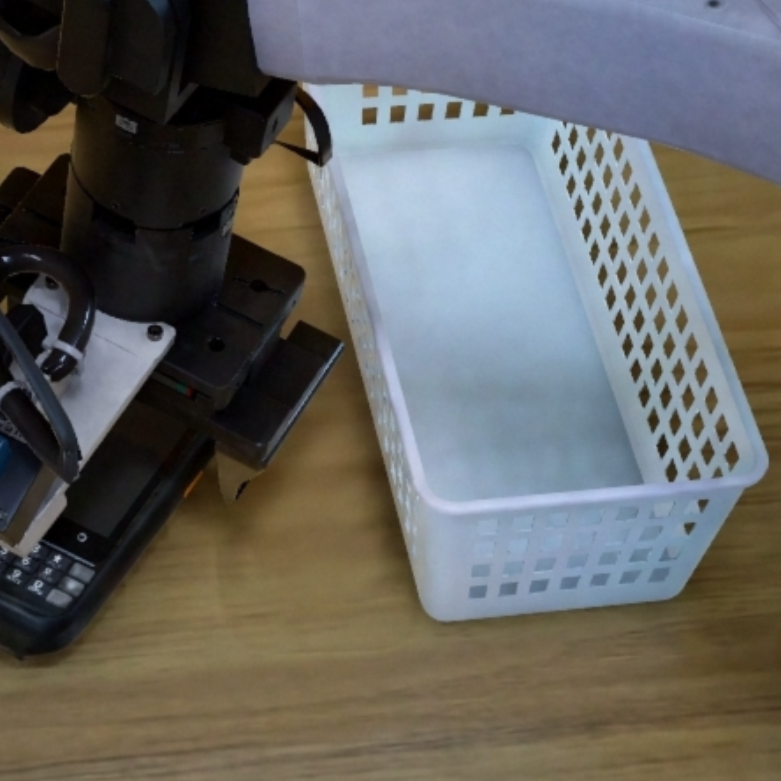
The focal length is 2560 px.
how wide would u say the white plastic basket is Looks like 13.2 centimetres.
Find the depth of the white plastic basket. Roughly 102.9 centimetres from the viewpoint.
